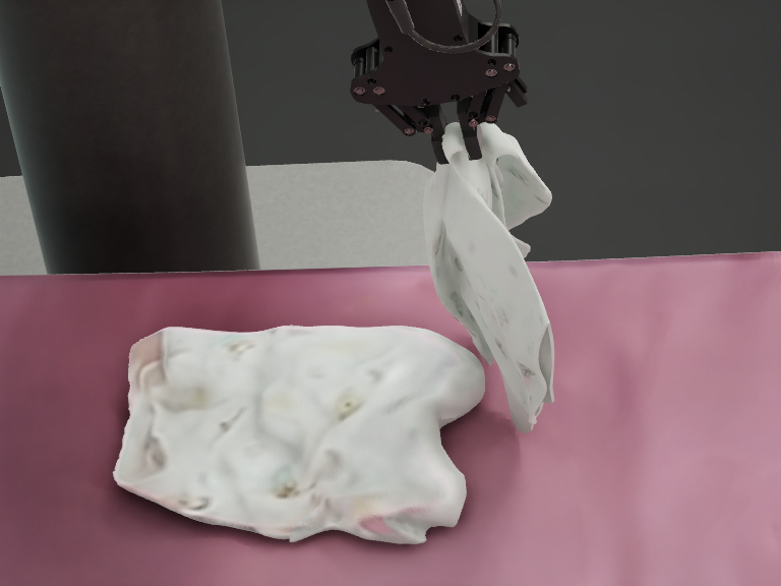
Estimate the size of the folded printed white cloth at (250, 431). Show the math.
Physical size ≈ 20.0 cm
Edges: (124, 429), (440, 435)
Apparent size = √((440 − 124)² + (435 − 429)²) = 316 px
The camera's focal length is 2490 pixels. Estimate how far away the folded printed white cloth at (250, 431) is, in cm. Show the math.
Distance from the camera = focal length × physical size ÷ apparent size = 2490 × 20.0 ÷ 316 = 157.6 cm
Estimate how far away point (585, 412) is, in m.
1.560
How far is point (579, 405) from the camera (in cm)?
156.4
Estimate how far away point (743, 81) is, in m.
2.715
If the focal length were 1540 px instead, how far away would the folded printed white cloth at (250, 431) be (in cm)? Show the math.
Distance from the camera = focal length × physical size ÷ apparent size = 1540 × 20.0 ÷ 316 = 97.5 cm
